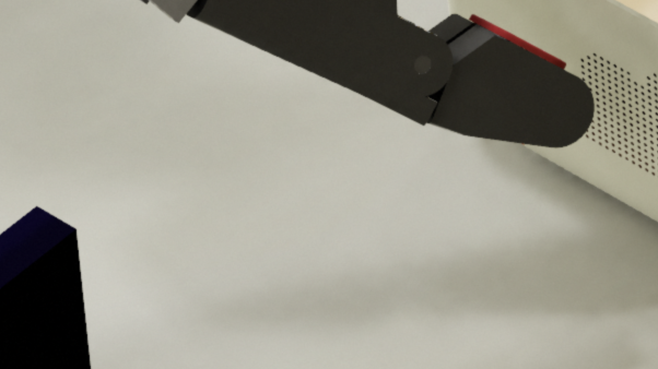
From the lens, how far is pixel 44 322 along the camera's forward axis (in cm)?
115.7

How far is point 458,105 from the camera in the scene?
171.5 cm

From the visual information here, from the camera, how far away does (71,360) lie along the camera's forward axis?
1172 millimetres

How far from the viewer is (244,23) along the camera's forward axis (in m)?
1.681

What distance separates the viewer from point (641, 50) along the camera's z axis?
1764 millimetres

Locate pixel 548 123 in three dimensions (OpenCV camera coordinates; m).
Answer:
(0.072, -0.020, 1.727)

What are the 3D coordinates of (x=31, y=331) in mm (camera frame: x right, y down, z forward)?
(-65, 32, 1155)

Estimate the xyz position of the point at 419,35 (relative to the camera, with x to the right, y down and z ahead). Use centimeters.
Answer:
(2.9, -4.8, 170.3)

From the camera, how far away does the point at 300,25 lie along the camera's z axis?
1688mm

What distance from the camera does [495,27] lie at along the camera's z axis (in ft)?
5.650

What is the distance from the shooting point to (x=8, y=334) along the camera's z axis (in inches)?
45.22

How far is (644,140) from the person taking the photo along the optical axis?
5.886 feet
